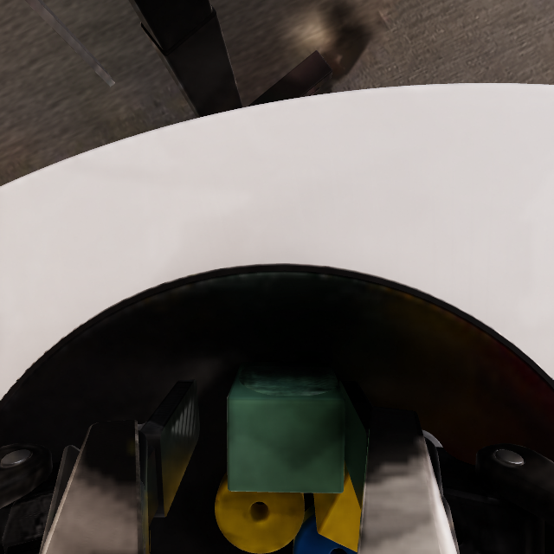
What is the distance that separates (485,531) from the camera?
6.7 centimetres

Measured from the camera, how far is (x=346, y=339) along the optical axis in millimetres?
134

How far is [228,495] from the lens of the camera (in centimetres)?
13.7

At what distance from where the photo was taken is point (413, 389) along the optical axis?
0.438 ft

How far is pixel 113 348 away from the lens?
10.7 cm

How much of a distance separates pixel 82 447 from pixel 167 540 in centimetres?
11.2

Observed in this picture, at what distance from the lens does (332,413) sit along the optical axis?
4.25 inches

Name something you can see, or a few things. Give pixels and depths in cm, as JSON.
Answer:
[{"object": "green block", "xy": [298, 409], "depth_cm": 10.8}]

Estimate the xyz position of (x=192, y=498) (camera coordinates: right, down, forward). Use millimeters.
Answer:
(-36, 94, 148)

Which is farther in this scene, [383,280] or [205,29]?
[205,29]

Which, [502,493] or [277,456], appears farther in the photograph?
[277,456]

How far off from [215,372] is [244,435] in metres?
0.040

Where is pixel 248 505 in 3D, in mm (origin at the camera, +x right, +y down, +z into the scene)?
(-11, 90, 137)

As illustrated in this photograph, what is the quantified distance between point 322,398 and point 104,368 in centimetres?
7.0

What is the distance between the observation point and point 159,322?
0.110m

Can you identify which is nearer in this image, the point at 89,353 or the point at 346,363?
the point at 89,353

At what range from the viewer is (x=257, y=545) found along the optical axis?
13.7 centimetres

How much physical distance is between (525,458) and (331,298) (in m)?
0.060
